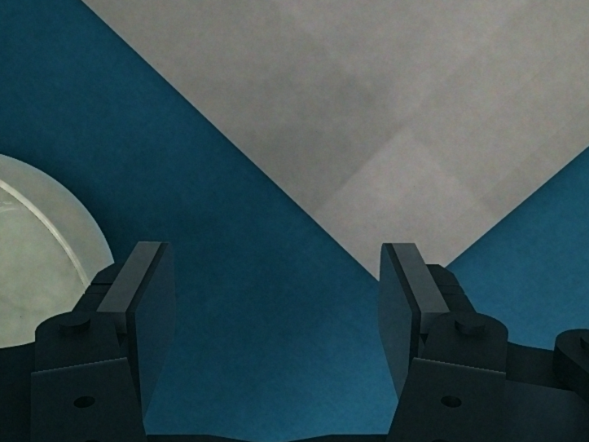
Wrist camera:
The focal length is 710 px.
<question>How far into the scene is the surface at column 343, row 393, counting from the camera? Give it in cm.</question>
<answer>29.4</answer>
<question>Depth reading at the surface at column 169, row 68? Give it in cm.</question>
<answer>25.8</answer>
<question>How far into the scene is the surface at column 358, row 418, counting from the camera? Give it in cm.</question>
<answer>29.7</answer>
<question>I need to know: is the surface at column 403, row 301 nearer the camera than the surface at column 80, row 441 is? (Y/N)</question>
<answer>N</answer>
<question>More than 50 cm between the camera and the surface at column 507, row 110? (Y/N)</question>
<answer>N</answer>
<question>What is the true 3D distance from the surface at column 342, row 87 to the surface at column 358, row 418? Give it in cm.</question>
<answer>13.9</answer>
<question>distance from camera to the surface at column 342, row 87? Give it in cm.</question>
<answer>24.9</answer>
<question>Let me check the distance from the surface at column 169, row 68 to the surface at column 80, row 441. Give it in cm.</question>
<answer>19.9</answer>
